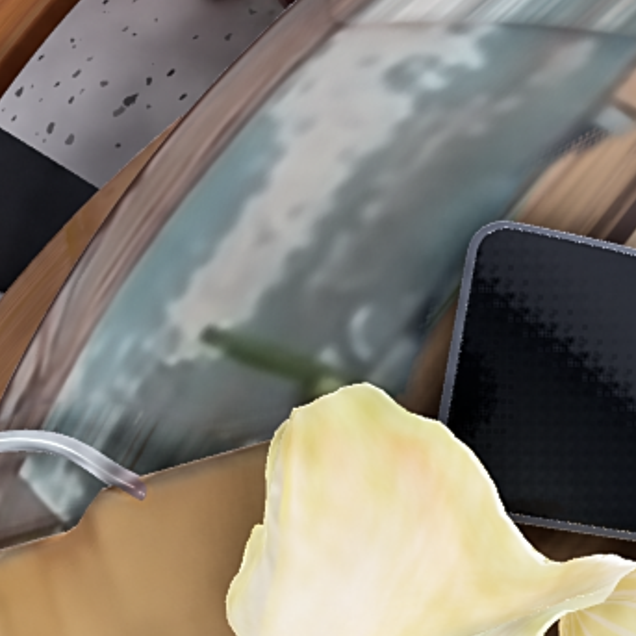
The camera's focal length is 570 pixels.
Of the cabbage leaf at pixel 414,594 and the spot at pixel 262,458, the more distant from the viewpoint is the spot at pixel 262,458.
The phone at pixel 588,347 appears at a camera distance of 11.9 centimeters.
From where the picture was taken, the spot at pixel 412,594 is about 7.8 centimeters away.
Checking the spot at pixel 12,575 against the spot at pixel 362,471, the one with less depth is the spot at pixel 362,471.
distance from the cabbage leaf at pixel 414,594 to the spot at pixel 12,575 is roughly 11.7 centimeters
The z-distance from the camera to the spot at pixel 458,407 is 12.4 centimeters.
The depth of the spot at pixel 225,527 is 11.9 centimeters.
The spot at pixel 164,488 has a depth from the camera of 12.4 centimeters.
